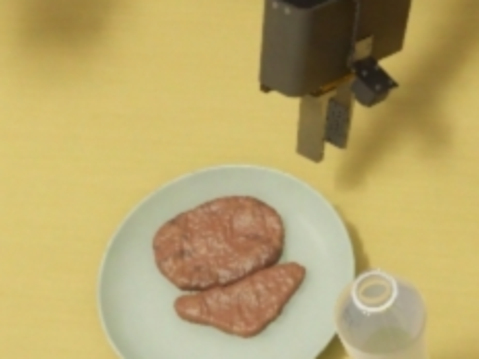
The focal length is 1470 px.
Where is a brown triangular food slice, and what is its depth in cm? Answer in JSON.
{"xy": [257, 294], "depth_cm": 122.2}
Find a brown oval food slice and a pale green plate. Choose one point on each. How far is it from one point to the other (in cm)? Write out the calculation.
Brown oval food slice: pixel (188, 238), depth ≈ 125.4 cm
Pale green plate: pixel (153, 335), depth ≈ 123.7 cm
Offset across the image ≈ 8.7 cm
Depth offset = 125.4 − 123.7 = 1.7 cm
Total distance = √(offset across the image² + depth offset²) = √(8.7² + 1.7²) = 8.9 cm
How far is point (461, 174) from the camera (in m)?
1.256
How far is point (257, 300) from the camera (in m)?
1.220
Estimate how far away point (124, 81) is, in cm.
136.4
